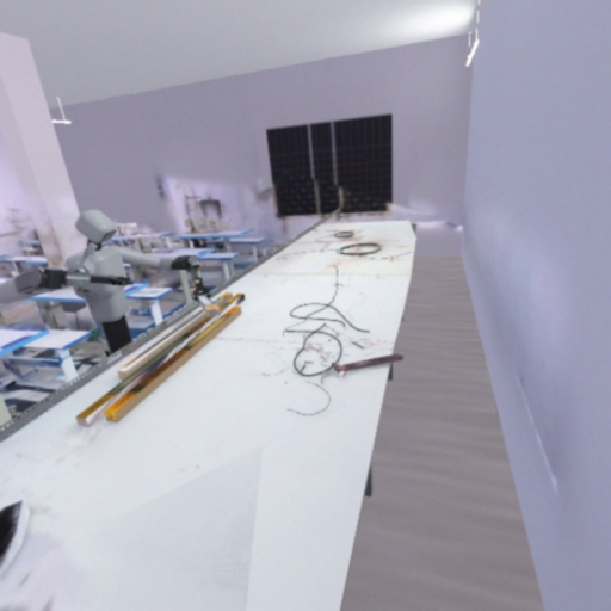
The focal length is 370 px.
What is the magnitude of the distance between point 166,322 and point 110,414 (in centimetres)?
87.2

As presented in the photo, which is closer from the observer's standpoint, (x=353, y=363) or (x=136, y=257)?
(x=353, y=363)

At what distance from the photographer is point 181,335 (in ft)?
6.333

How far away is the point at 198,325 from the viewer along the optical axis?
2041 millimetres

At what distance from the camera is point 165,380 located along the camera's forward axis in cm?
161.2

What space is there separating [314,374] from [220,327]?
0.711 meters

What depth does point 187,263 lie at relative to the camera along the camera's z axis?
2216mm

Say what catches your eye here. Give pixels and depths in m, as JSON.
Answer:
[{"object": "tube light box", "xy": [115, 412], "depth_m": 1.359}, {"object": "slotted metal rail", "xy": [20, 423], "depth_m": 1.420}, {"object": "reddish-brown hammer", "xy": [400, 356], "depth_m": 1.573}]

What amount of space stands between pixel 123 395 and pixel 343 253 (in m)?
2.310

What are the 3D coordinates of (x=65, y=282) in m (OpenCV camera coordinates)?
(-0.900, -0.087, 1.399)

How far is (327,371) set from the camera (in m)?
1.550

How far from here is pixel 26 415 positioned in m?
1.441

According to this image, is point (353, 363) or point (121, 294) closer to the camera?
point (353, 363)

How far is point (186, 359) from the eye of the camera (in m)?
1.751

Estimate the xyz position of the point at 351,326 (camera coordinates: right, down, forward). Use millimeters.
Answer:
(238, 108, 1938)

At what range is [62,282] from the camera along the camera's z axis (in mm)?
1400

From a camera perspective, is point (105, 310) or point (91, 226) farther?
point (105, 310)

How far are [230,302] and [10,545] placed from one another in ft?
5.131
